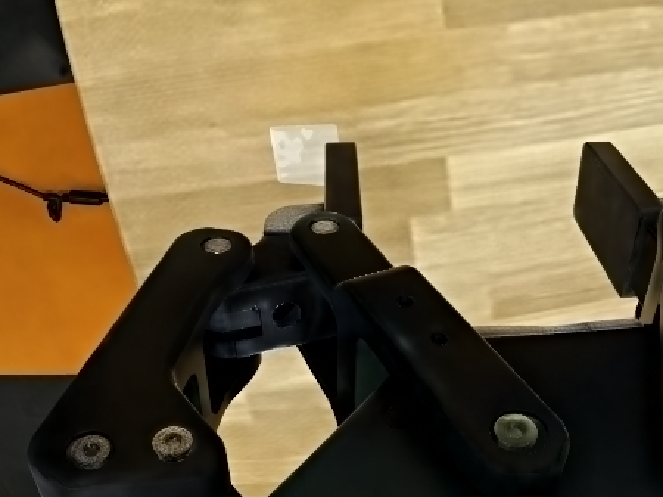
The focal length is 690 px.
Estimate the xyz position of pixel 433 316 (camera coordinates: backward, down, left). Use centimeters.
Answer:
(-9.1, 0.9, -1.3)

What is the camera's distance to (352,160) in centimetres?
14.9

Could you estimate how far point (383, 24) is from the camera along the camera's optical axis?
25.4cm

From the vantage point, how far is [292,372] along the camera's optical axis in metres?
0.350

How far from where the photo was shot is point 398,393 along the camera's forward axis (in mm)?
88

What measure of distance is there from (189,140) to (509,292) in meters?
0.164

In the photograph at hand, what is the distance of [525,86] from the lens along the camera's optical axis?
26.7 cm

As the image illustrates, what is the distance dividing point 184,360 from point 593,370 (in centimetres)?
5.6

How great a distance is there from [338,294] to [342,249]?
0.043 ft

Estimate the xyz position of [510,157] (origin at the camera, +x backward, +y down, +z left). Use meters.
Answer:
(-0.284, -0.038, -0.076)

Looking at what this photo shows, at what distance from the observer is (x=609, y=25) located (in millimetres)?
253

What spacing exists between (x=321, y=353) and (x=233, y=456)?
28.7cm

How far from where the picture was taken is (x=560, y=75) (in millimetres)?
265

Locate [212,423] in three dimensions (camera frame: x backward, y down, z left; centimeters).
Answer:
(-11.1, 2.9, 1.9)

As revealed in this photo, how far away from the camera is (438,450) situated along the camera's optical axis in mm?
80

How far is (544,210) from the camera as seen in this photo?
0.298 metres
